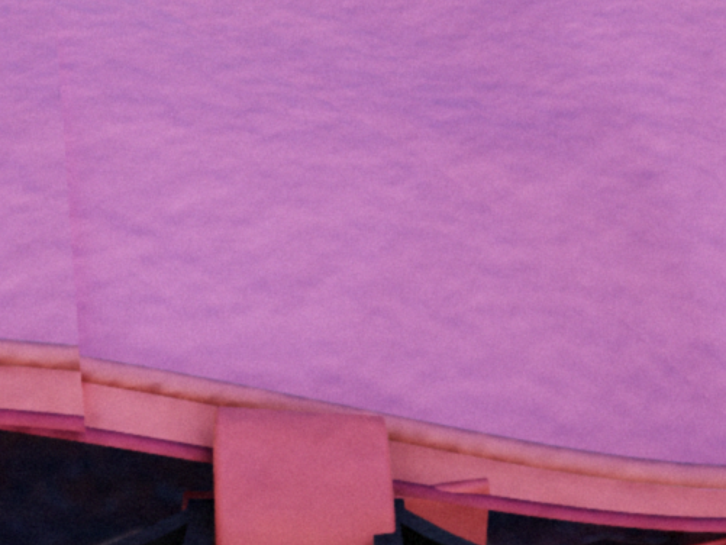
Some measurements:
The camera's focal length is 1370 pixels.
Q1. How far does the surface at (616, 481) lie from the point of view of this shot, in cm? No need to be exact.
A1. Estimated at 12 centimeters.

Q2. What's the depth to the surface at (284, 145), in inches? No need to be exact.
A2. Roughly 6 inches from the viewpoint.

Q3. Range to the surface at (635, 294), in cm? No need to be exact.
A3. The depth is 13 centimeters.

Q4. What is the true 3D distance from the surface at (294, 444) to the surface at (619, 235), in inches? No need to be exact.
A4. ~2 inches

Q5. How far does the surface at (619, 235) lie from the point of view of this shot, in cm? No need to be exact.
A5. Depth: 14 centimeters.

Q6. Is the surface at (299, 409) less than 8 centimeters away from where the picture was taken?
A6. no

